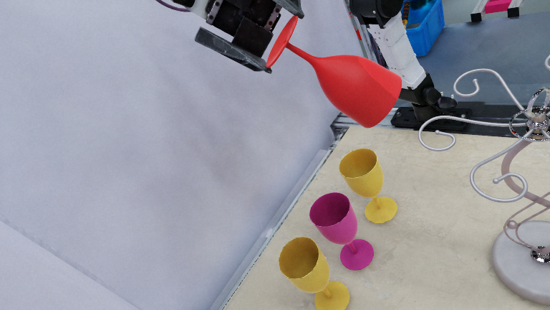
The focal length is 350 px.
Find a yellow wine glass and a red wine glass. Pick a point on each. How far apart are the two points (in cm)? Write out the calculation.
Yellow wine glass: pixel (354, 166), depth ≈ 77.3 cm
Red wine glass: pixel (357, 83), depth ≈ 44.4 cm
Gap in the image plane ≈ 13.6 cm
Depth gap = 77.3 - 44.4 = 32.9 cm
Straight-line distance = √(gap in the image plane² + depth gap²) = √(13.6² + 32.9²) = 35.6 cm
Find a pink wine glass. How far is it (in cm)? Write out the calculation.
Pixel: (336, 220)
Opposite edges: (320, 196), (369, 264)
Span in pixels = √((369 - 320)² + (264 - 196)²) = 84 px
Actual span ≈ 18.4 cm
Depth = focal length × actual span / span in pixels = 350 × 18.4 / 84 = 76.7 cm
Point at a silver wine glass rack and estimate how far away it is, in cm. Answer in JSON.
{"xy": [523, 269], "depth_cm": 57.3}
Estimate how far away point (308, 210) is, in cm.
92.1
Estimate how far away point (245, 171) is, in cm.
90.5
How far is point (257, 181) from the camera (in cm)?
93.9
